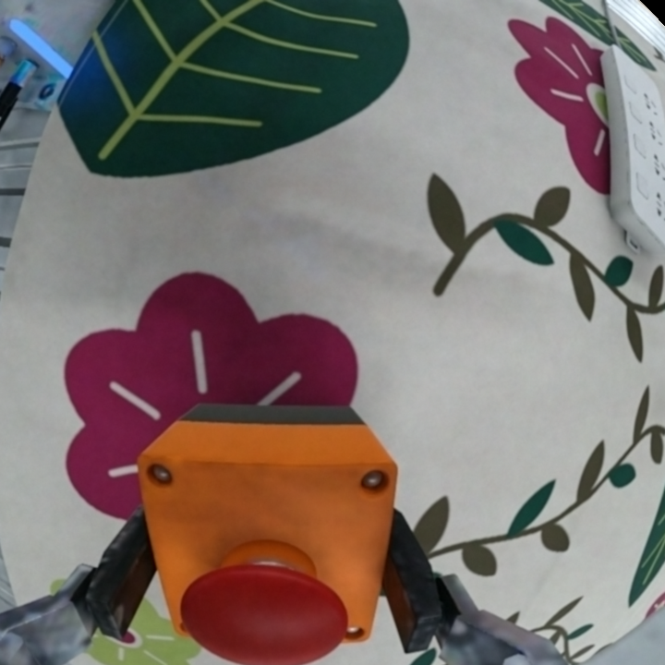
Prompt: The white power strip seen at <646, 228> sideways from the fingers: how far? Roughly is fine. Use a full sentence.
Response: With respect to the gripper tips, the lateral displacement of the white power strip seen at <646, 228> is 0.26m right.

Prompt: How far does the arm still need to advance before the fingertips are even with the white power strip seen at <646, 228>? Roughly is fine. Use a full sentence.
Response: Moving straight along its axis, the tool tip reaches the level of the white power strip seen at <646, 228> after 0.04m.

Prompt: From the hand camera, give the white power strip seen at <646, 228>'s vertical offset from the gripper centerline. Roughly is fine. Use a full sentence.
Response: Aligning the fingers with the white power strip seen at <646, 228>, as seen in the wrist camera, takes a vertical move of 0.15m up.

